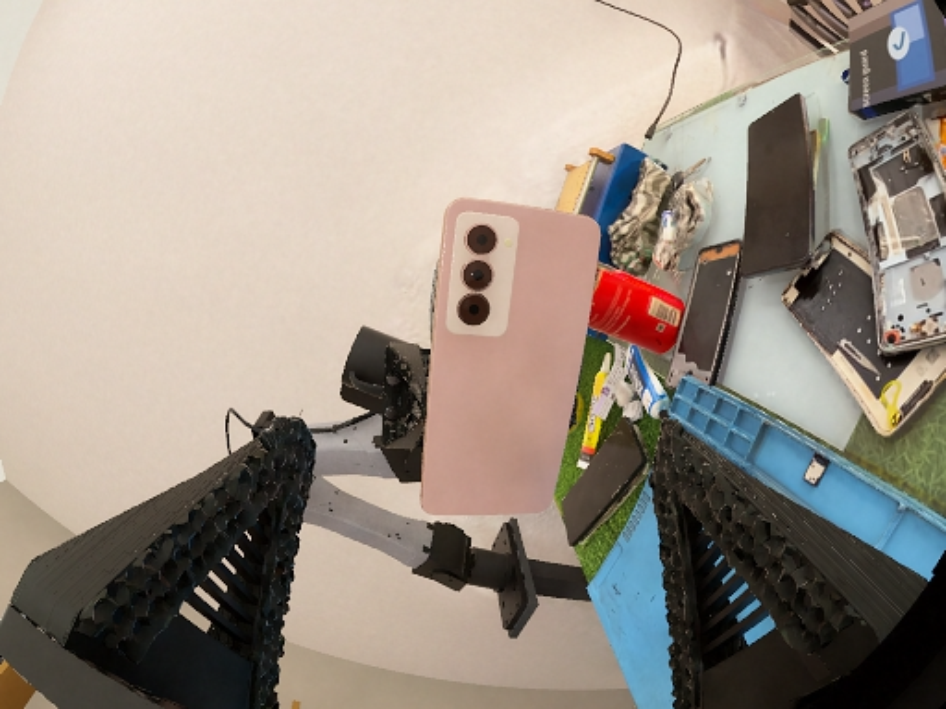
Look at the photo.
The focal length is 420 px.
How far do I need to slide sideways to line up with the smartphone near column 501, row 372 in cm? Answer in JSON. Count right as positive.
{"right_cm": 0.9}
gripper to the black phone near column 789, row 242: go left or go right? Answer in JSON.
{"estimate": "right"}
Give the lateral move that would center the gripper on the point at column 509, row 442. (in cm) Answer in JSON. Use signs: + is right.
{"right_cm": 1.4}
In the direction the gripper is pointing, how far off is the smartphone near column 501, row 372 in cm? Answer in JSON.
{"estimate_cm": 8.2}
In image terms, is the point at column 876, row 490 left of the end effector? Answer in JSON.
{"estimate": false}
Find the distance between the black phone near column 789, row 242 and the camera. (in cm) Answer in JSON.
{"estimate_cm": 23.3}
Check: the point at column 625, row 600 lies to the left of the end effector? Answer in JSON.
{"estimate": false}
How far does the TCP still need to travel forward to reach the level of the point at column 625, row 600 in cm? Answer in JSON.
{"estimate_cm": 6.9}
